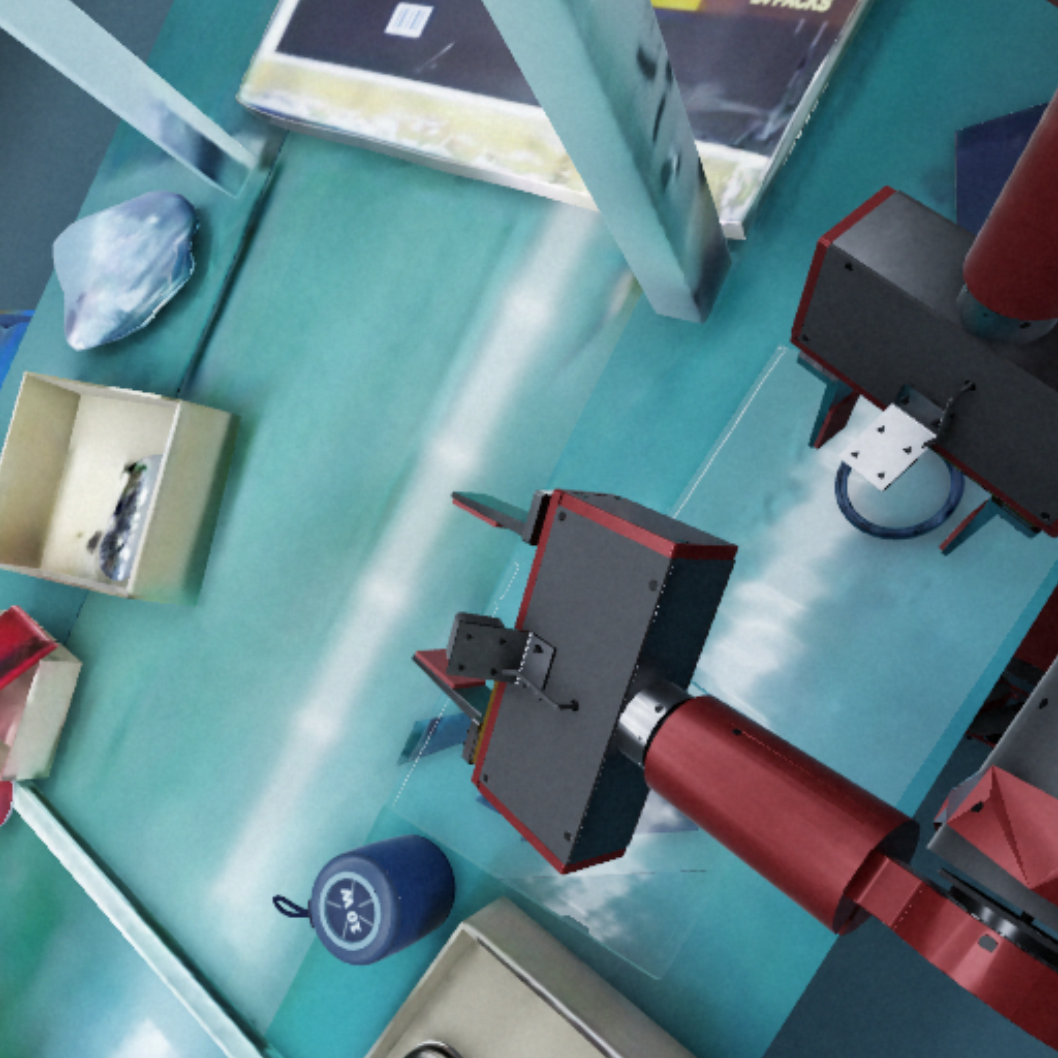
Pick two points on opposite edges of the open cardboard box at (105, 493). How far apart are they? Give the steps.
Actual span ≈ 21.2 cm
Edge pixels: (83, 588), (129, 391)
Span in the image = √((129 − 83)² + (588 − 391)²) = 202 px
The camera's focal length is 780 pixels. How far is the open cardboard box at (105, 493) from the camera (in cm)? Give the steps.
Distance = focal length × actual span ÷ span in the image = 780 × 21.2 ÷ 202 = 81.9 cm
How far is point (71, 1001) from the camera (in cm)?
74.9
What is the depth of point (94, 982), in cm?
73.8
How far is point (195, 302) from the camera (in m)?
0.809
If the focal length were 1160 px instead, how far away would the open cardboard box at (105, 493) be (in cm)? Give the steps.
Distance = focal length × actual span ÷ span in the image = 1160 × 21.2 ÷ 202 = 121.7 cm
